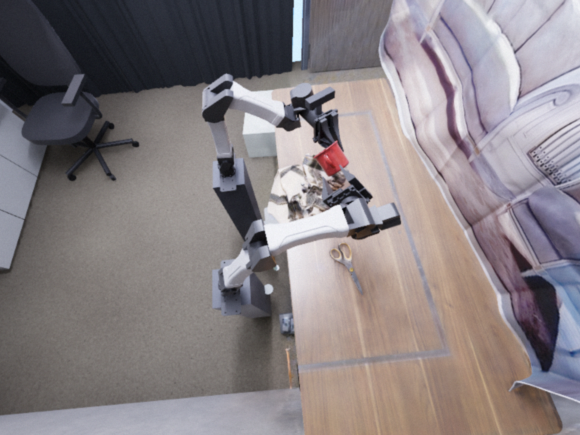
1. Between the surface at <371, 377> and the red cup located at <328, 165>, how far is it?
2.2 feet
2. Where along the depth axis is the red cup located at <328, 165>, counting from the camera?
2.7 feet
3. I'd like to know the distance between the surface at <230, 397> and the surface at <427, 166>.
5.2 feet
4. Find the distance between the surface at <387, 35> and the camera.
4.3 feet
